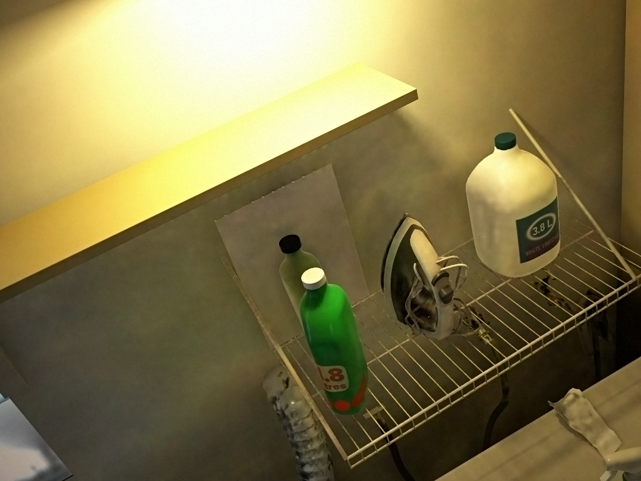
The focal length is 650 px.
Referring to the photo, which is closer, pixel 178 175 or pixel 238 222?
pixel 178 175

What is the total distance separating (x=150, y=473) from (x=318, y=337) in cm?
55.2

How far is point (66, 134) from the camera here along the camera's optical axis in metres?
0.952

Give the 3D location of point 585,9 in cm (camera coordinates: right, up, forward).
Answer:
(52.4, 45.6, 128.8)

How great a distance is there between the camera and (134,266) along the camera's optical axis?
1.094m

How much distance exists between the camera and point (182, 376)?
1.240 meters

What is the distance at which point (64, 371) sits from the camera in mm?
1122

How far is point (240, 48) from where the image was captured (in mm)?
1012

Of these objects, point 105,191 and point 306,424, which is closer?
point 105,191

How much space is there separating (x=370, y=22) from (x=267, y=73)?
20.0cm

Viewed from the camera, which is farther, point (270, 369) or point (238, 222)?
point (270, 369)

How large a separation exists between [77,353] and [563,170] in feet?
3.545

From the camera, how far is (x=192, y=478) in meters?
1.370

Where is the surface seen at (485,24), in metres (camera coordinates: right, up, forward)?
(0.303, 0.396, 1.197)

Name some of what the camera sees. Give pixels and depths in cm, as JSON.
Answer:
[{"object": "green bottle", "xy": [329, 309], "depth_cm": 100.9}, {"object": "clothes iron", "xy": [407, 292], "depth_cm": 118.2}, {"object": "crumpled paper towel", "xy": [593, 425], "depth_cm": 129.4}, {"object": "white jug", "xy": [506, 183], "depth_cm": 118.5}]

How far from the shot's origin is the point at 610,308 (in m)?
1.796

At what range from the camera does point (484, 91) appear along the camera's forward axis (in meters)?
1.265

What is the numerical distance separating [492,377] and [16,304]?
806 mm
